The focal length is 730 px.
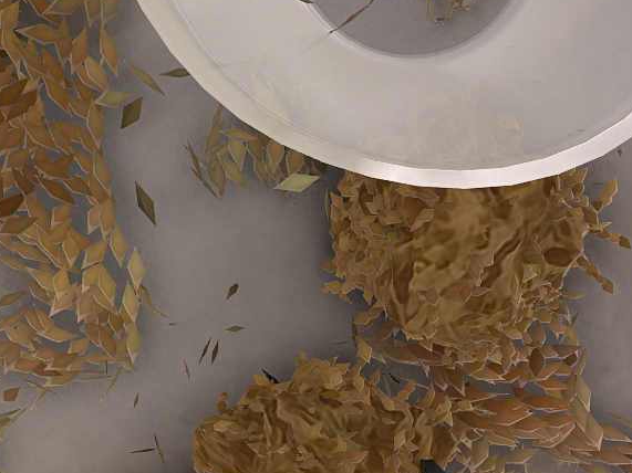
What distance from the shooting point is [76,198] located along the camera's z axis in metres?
0.156

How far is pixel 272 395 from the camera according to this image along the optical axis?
130mm

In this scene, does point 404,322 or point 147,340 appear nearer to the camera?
point 404,322

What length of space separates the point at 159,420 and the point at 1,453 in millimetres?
38

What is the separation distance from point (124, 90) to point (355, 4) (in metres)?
0.050

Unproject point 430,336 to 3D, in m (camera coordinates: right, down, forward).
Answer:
(0.021, 0.019, 0.136)

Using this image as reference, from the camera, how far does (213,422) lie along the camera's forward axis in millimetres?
131

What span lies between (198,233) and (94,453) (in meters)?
0.058

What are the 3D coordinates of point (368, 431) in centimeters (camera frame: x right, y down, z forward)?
(1.0, 3.6, 13.5)

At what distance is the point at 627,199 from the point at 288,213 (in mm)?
72

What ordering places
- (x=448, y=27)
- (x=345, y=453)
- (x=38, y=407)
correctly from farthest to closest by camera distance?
(x=38, y=407), (x=448, y=27), (x=345, y=453)

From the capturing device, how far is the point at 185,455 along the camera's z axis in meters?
0.170

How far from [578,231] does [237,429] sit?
0.239 ft

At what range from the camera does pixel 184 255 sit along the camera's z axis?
15.8 centimetres

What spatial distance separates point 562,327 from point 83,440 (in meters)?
0.109

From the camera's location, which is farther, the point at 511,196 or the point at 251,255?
the point at 251,255

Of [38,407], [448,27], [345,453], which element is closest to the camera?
[345,453]

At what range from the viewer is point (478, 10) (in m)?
0.146

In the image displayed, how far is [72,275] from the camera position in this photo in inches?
6.29

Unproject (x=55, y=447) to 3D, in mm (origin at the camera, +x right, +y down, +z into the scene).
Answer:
(-60, 48, 170)

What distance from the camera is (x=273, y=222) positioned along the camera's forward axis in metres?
0.157

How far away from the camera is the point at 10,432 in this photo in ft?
0.554
